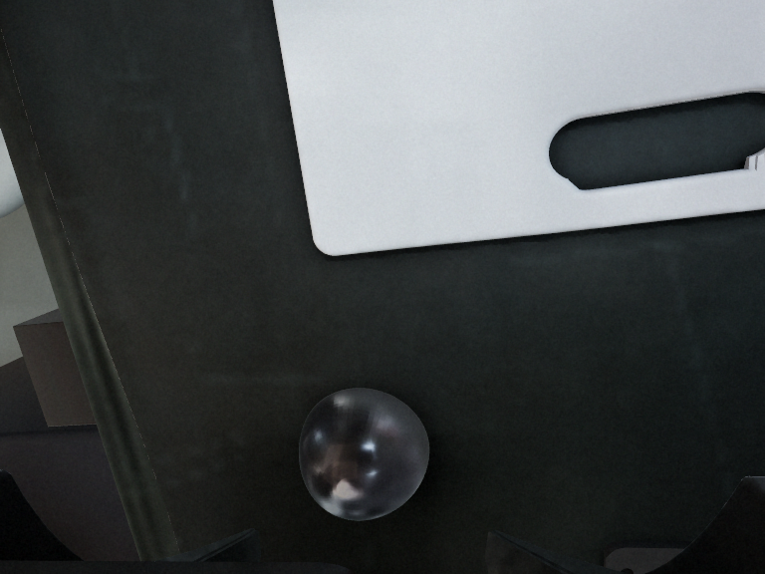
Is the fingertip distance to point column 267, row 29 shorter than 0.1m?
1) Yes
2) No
2
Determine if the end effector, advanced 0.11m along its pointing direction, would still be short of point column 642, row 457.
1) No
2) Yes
1
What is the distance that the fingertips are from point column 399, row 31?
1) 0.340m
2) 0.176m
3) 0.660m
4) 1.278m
2
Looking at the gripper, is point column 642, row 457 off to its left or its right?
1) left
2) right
2
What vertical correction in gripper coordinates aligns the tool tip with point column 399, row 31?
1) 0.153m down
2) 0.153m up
2
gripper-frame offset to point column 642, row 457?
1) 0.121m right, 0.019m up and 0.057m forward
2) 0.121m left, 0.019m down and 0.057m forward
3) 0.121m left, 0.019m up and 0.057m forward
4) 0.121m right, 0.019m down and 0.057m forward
4
